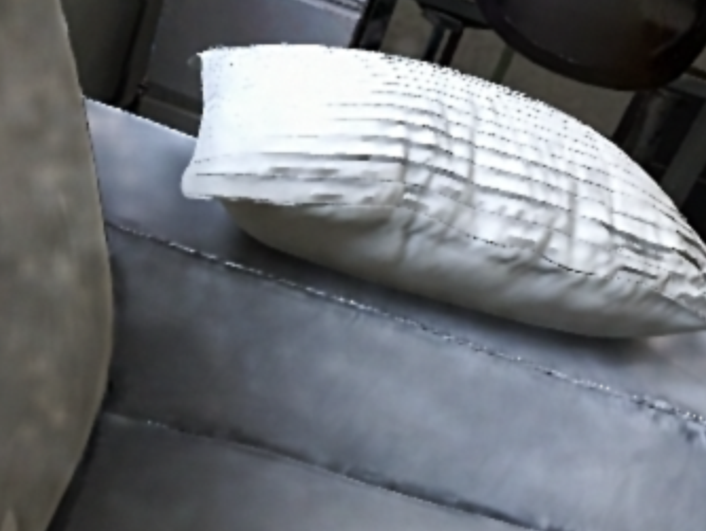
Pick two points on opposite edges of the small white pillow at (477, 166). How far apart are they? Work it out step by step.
Physical size: about 16.9 cm
Edges: (442, 299), (500, 86)
Apparent size = sqrt((500 - 442)^2 + (299 - 86)^2) = 221 px
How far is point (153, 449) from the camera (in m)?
0.42
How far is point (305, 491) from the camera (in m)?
0.42
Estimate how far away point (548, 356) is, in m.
0.47
